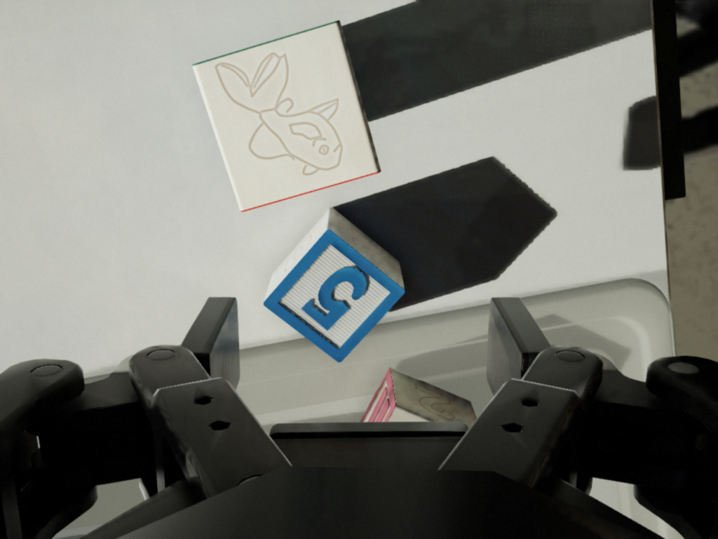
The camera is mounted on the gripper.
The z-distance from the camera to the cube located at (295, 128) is 16 cm.
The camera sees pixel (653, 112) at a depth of 25 cm.
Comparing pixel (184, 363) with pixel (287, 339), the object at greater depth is pixel (287, 339).
